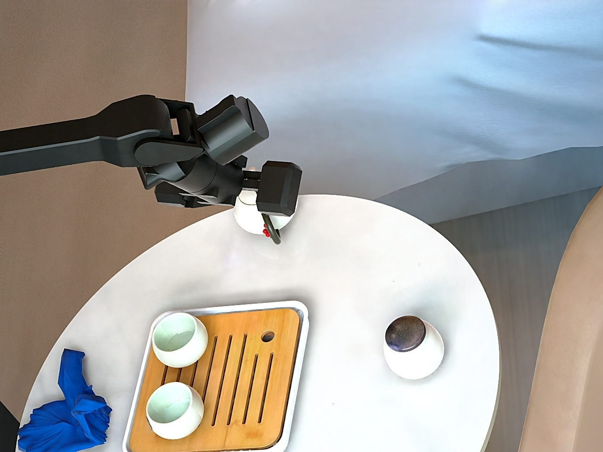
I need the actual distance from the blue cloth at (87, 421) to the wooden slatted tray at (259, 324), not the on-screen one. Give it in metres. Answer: Approximately 0.23 m.
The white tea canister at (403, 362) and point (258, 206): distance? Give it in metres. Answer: Approximately 0.27 m.
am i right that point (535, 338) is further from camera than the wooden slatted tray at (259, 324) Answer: Yes.
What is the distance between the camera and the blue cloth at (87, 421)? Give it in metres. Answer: Approximately 2.04 m.
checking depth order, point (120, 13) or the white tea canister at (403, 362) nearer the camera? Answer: The white tea canister at (403, 362).
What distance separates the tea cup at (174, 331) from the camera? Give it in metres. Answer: Approximately 2.08 m.
